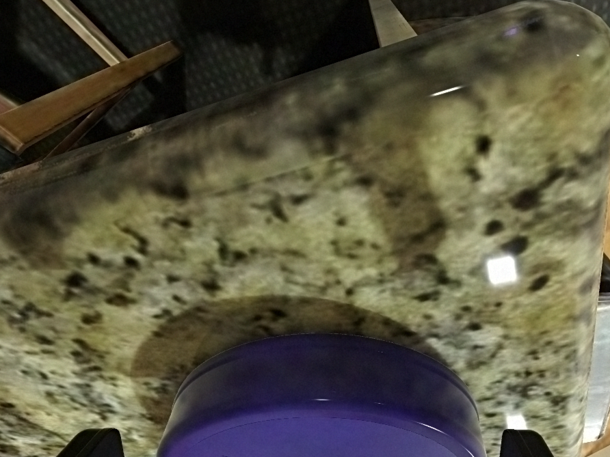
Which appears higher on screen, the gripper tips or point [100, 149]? Point [100, 149].
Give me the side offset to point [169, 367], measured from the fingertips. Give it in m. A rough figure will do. Left by 0.05 metres.
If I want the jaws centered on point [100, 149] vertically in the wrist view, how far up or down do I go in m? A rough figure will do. Up by 0.07 metres.
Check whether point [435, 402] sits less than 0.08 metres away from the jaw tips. Yes.
